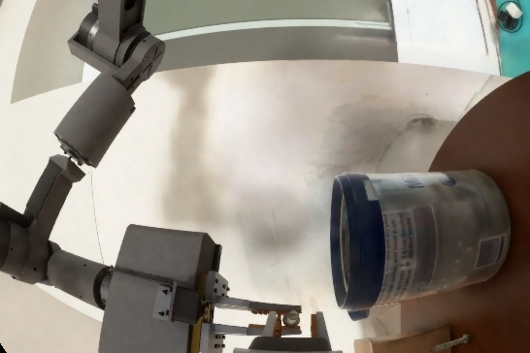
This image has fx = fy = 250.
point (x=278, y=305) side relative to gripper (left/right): left
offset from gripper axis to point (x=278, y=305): left by 14 mm; down by 14 mm
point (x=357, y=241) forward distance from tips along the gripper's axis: 40 mm
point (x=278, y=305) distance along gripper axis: 35 mm
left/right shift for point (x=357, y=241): right by 43 mm
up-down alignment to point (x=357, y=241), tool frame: up by 38 mm
